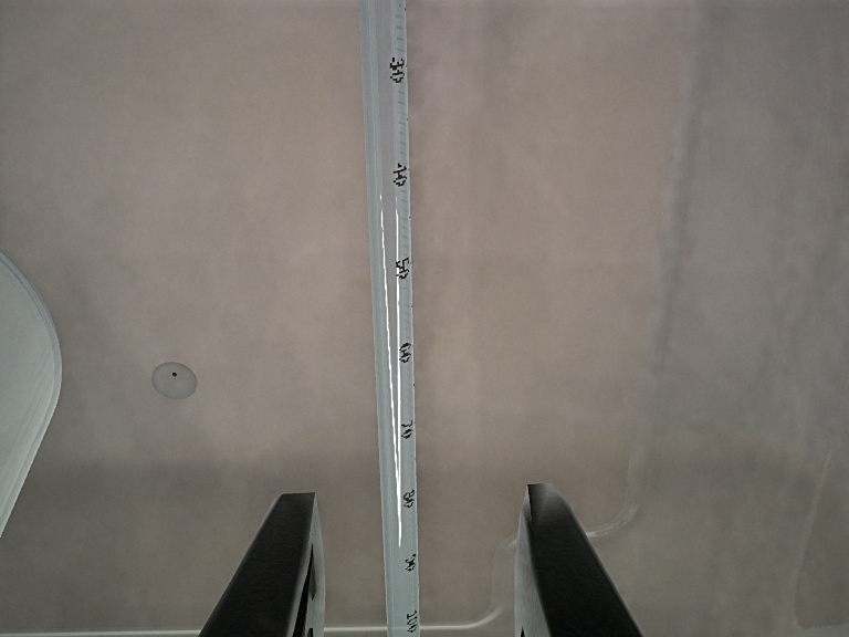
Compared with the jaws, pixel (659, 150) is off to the right.
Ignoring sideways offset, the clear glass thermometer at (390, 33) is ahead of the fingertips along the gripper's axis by 0.035 m.
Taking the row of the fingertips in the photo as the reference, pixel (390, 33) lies above it.
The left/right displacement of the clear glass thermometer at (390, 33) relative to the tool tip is 0.003 m to the left.
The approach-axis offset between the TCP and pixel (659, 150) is 0.038 m.
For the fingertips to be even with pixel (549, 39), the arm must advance 0.040 m.
